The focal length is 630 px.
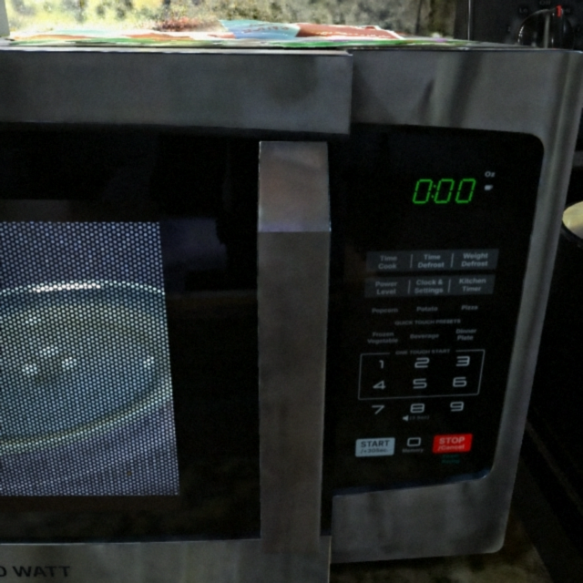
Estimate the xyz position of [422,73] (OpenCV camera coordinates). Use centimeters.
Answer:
(5.1, -8.5, 24.3)

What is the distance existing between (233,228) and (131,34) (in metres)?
0.14

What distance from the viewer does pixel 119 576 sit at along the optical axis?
0.999 feet

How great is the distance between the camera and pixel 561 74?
248 mm

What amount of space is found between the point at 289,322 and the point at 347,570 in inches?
8.78

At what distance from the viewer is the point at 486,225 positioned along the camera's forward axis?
273 mm

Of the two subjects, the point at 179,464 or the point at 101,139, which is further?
the point at 179,464

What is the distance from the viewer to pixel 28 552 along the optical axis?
0.30 m

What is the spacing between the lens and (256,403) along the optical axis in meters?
0.27

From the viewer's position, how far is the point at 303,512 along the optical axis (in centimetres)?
24.7

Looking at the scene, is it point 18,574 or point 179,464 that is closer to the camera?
point 179,464

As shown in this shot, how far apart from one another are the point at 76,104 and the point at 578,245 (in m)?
0.34

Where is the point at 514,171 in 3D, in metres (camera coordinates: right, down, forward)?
(0.094, -0.051, 0.264)

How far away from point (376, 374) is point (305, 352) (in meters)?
0.09

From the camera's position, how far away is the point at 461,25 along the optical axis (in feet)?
1.79

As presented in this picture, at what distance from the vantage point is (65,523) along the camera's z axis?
0.961ft

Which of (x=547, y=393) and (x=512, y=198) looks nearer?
(x=512, y=198)
